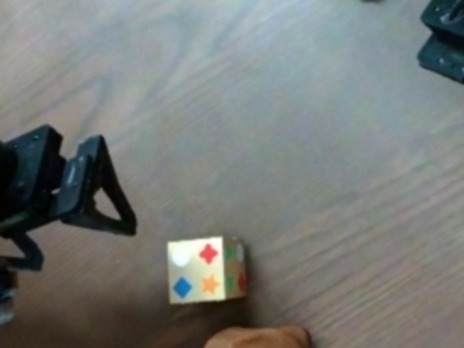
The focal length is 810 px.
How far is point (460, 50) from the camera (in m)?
0.523
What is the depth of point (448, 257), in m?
0.660
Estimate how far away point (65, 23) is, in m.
0.795
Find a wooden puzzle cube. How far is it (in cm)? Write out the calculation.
Location: (191, 273)
Opposite edges: (169, 272), (244, 268)
Size in the image = sqrt((244 - 169)^2 + (272 - 268)^2) = 75 px
True size ≈ 6.4 cm
Distance = focal length * true size / size in the image = 810 * 6.4 / 75 = 69.1 cm
